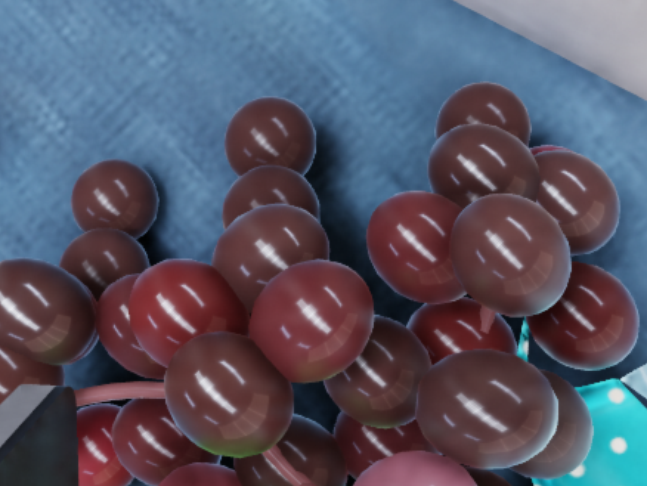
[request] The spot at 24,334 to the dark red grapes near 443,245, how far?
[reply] 7.5 centimeters
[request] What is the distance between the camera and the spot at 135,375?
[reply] 22.3 centimeters
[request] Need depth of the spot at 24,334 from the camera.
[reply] 17.3 centimeters
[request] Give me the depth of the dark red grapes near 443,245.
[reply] 16.8 centimeters
